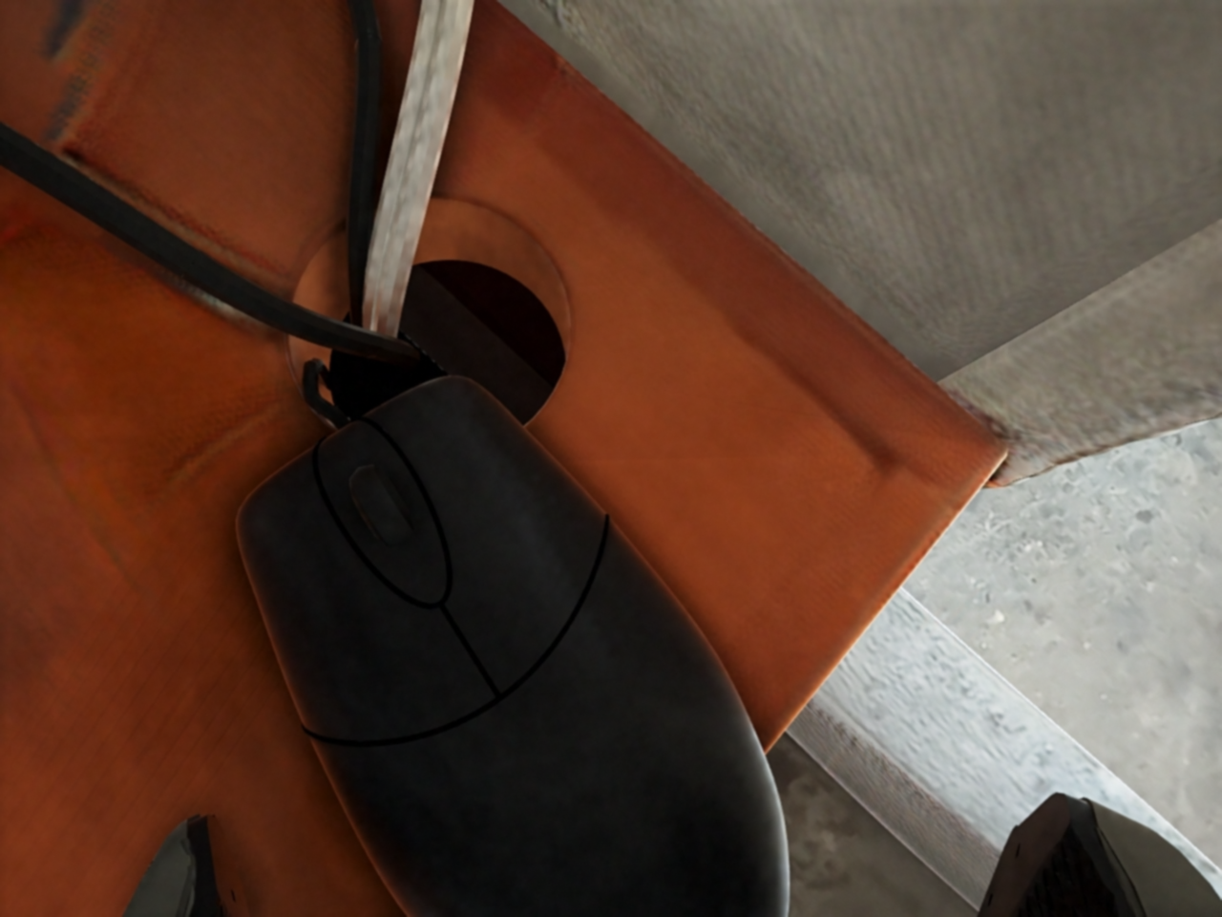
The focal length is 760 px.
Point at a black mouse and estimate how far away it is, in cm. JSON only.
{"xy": [419, 532], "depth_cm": 10.9}
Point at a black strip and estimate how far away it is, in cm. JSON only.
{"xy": [312, 371], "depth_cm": 13.8}
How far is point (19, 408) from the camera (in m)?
0.14
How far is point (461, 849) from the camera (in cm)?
9.7
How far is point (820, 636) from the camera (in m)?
0.14
